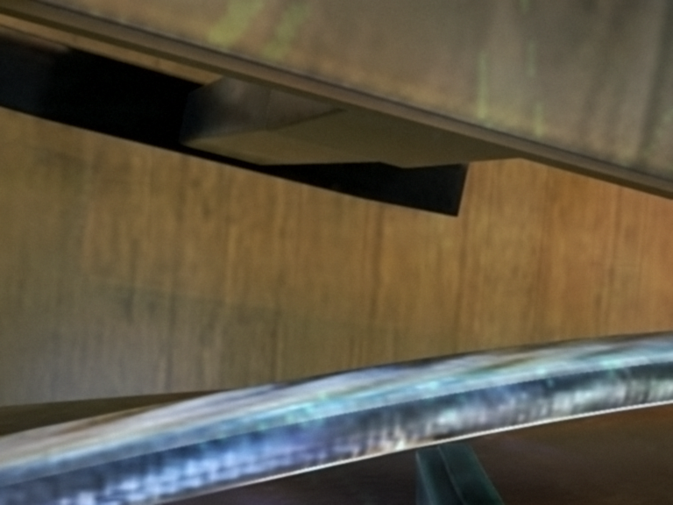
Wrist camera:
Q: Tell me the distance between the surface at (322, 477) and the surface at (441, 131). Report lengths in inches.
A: 5.9
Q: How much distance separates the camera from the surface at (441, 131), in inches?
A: 12.0
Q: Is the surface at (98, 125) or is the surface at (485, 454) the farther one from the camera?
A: surface at (98, 125)
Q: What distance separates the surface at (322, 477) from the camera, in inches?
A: 8.9
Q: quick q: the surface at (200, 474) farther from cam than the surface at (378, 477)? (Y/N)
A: N
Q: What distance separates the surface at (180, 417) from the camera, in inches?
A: 5.9
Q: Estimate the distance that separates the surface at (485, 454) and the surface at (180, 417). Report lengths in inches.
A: 5.3
